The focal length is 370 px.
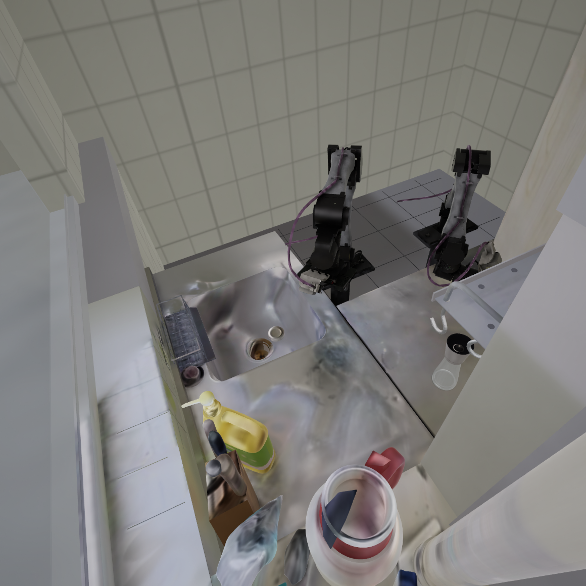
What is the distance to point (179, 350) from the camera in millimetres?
1155

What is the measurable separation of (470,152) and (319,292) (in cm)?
57.7

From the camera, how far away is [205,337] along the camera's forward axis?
46.48 inches

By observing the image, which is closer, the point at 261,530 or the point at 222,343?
the point at 261,530

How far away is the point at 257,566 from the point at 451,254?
33.62 inches

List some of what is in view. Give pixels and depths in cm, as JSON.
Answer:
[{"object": "clear plastic bag", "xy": [238, 576], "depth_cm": 57.3}, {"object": "wire rack", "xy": [189, 349], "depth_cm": 114.8}]

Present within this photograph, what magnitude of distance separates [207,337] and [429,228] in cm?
92.3

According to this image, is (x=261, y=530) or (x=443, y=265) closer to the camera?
(x=261, y=530)

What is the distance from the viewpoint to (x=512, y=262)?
1.981ft

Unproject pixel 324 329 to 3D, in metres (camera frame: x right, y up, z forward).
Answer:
(0.100, -0.115, 1.178)

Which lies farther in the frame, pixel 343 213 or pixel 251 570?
pixel 343 213

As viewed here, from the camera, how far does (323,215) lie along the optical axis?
35.00 inches

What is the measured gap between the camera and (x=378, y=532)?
41.0 centimetres

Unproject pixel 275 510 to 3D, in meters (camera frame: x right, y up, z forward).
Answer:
(-0.032, -0.403, 0.679)

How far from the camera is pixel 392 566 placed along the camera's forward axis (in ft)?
1.544

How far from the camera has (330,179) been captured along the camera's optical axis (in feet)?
3.097

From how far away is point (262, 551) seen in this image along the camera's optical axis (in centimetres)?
59.1

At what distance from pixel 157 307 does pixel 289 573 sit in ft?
2.733
